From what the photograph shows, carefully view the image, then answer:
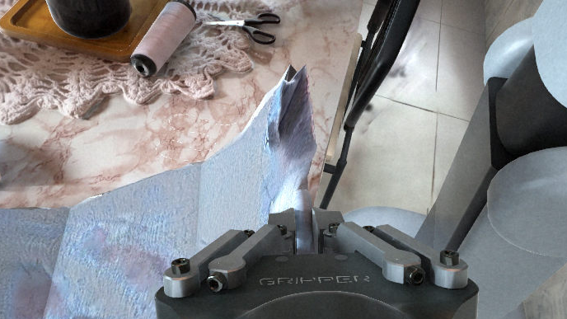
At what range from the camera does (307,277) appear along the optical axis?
5.01 inches

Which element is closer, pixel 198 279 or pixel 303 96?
pixel 198 279

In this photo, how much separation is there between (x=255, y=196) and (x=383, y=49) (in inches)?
18.44

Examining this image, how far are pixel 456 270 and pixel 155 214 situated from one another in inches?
13.85

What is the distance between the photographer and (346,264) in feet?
0.445

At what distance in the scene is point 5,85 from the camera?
1.867 ft

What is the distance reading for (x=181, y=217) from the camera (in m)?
0.403

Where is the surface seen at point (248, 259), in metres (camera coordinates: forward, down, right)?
(0.132, 0.031, -0.011)

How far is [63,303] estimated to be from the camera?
0.408 meters

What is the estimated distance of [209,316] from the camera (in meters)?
0.109

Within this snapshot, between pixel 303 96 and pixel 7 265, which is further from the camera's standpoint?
pixel 7 265

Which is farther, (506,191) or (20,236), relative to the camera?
(20,236)

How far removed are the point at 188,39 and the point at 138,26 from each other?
80 mm

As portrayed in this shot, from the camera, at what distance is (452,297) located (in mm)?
113

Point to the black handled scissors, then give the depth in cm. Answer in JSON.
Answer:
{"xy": [251, 30], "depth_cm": 68.8}

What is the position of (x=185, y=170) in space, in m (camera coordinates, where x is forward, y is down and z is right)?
(0.434, 0.011, -0.102)

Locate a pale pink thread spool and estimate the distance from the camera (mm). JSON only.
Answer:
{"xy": [152, 44], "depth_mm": 591}

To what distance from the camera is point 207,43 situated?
0.664 metres

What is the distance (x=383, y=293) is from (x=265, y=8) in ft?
2.278
